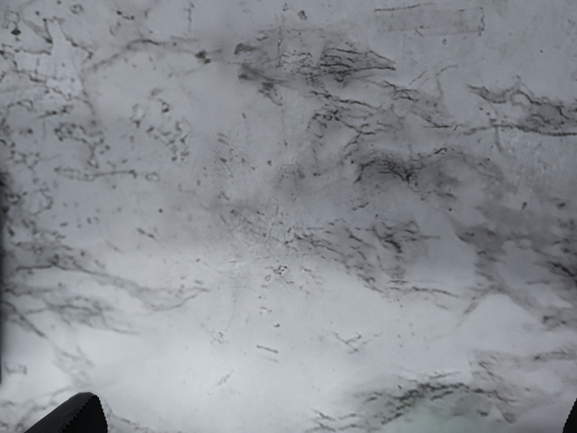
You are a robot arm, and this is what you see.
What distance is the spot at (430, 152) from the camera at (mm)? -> 240 mm.
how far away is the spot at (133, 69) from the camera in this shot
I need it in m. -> 0.226 m.
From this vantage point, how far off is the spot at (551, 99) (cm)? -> 24.5 cm.
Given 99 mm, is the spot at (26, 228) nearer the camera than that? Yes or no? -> No.
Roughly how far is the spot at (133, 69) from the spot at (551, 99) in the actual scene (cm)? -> 21.9 cm.
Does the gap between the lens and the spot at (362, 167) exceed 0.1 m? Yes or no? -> Yes.
